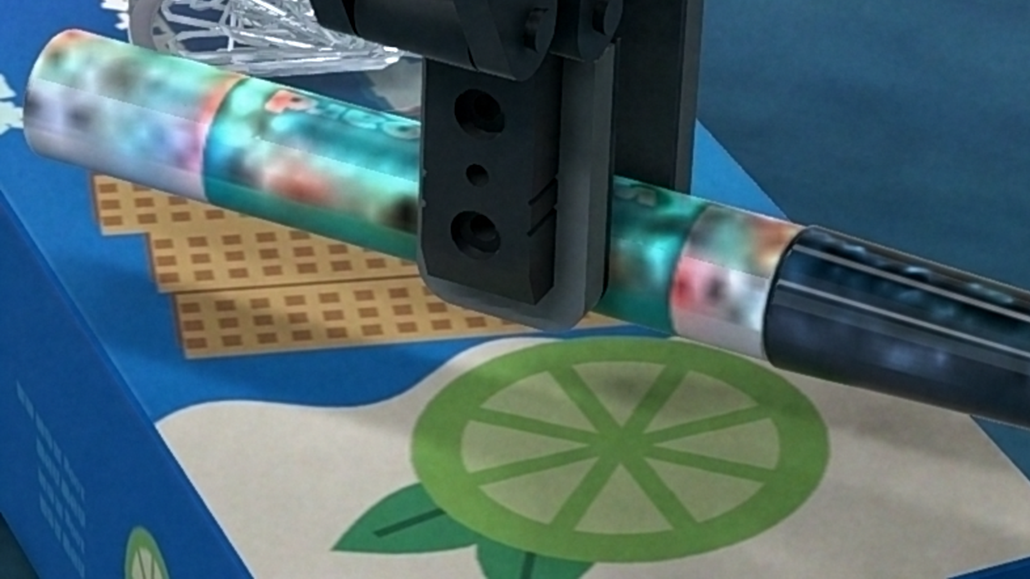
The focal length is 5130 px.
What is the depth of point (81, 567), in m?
0.651
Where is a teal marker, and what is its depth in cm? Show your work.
Location: (340, 155)
Edges: (212, 205), (248, 76)
Span in pixels = √((248 − 212)² + (205 − 76)²) = 134 px
Real span ≈ 1.6 cm
Depth = focal length × real span ÷ span in pixels = 5130 × 1.6 ÷ 134 = 61.3 cm
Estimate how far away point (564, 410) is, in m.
0.623
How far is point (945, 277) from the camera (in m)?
0.593
